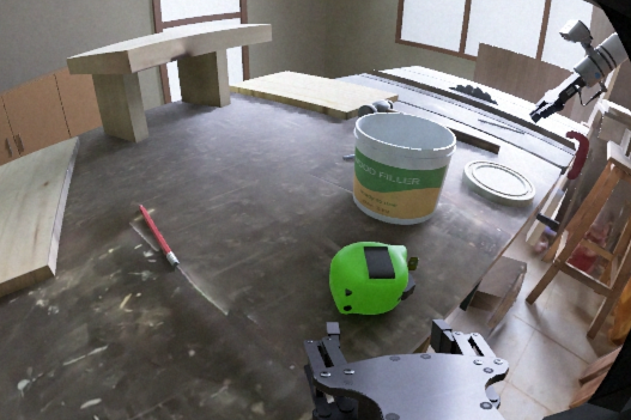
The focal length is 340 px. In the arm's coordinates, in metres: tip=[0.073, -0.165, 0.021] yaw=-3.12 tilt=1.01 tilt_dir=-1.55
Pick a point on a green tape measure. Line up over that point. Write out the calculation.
Green tape measure: at (378, 271)
Spot straight below the gripper: (376, 364)
Gap right in the image ~ 0.003 m
Gap up in the image ~ 0.058 m
Image right, in the arm's axes = (cos(yaw), sin(yaw)) = (cos(-3.12), sin(-3.12)) = (-1.000, -0.022)
Image up, in the arm's axes = (-sin(yaw), cos(yaw)) = (0.022, -1.000)
Move = gap right * image right + gap up * image up = 0.003 * (-1.000, -0.022) + 0.058 * (0.022, -1.000) = (-0.002, -0.058) m
Target = tip + move = (0.073, -0.165) + (-0.002, -0.058) = (0.071, -0.223) m
Length of the move = sqrt((-0.002)**2 + (-0.058)**2) = 0.058 m
Lined up before moving (within 0.02 m)? 0.058 >= 0.02, so no
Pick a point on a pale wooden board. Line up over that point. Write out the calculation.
Pale wooden board: at (14, 257)
Spot straight below the gripper: (376, 364)
Gap right in the image ~ -0.378 m
Gap up in the image ~ 0.076 m
Image right, in the arm's axes = (cos(yaw), sin(yaw)) = (cos(-3.12), sin(-3.12)) = (-1.000, -0.022)
Image up, in the arm's axes = (-sin(yaw), cos(yaw)) = (0.022, -1.000)
Move = gap right * image right + gap up * image up = -0.378 * (-1.000, -0.022) + 0.076 * (0.022, -1.000) = (0.380, -0.068) m
Target = tip + move = (0.073, -0.165) + (0.380, -0.068) = (0.453, -0.233) m
Length of the move = sqrt(0.380**2 + (-0.068)**2) = 0.386 m
Lined up before moving (within 0.02 m)? 0.386 >= 0.02, so no
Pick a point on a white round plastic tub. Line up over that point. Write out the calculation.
White round plastic tub: at (386, 165)
Spot straight below the gripper: (376, 364)
Gap right in the image ~ 0.023 m
Gap up in the image ~ 0.171 m
Image right, in the arm's axes = (cos(yaw), sin(yaw)) = (cos(-3.12), sin(-3.12)) = (-1.000, -0.022)
Image up, in the arm's axes = (-sin(yaw), cos(yaw)) = (0.022, -1.000)
Move = gap right * image right + gap up * image up = 0.023 * (-1.000, -0.022) + 0.171 * (0.022, -1.000) = (-0.019, -0.172) m
Target = tip + move = (0.073, -0.165) + (-0.019, -0.172) = (0.054, -0.337) m
Length of the move = sqrt((-0.019)**2 + (-0.172)**2) = 0.173 m
Lined up before moving (within 0.02 m)? 0.173 >= 0.02, so no
